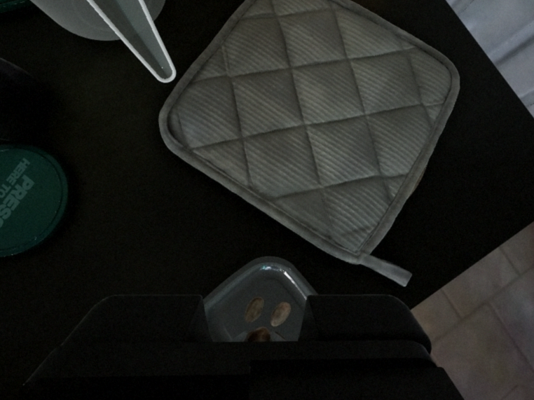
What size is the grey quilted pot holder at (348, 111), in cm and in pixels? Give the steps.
Real span ≈ 20.9 cm
Edge pixels: (208, 46), (420, 174)
Apparent span = √((420 - 208)² + (174 - 46)²) = 248 px
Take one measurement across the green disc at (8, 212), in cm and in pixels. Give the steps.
Real span ≈ 8.7 cm
Edge pixels: (8, 143), (8, 256)
Apparent span = 256 - 143 = 113 px
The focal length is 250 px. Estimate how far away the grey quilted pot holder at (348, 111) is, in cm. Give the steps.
Depth = focal length × real span / apparent span = 250 × 20.9 / 248 = 21.1 cm
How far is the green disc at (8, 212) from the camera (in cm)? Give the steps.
Depth = focal length × real span / apparent span = 250 × 8.7 / 113 = 19.2 cm
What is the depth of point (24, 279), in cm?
19.0
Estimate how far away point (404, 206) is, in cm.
22.2
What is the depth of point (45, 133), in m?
0.209
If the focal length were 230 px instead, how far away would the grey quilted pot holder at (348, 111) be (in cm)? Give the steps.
Depth = focal length × real span / apparent span = 230 × 20.9 / 248 = 19.4 cm
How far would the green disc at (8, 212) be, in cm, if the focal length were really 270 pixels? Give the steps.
Depth = focal length × real span / apparent span = 270 × 8.7 / 113 = 20.8 cm
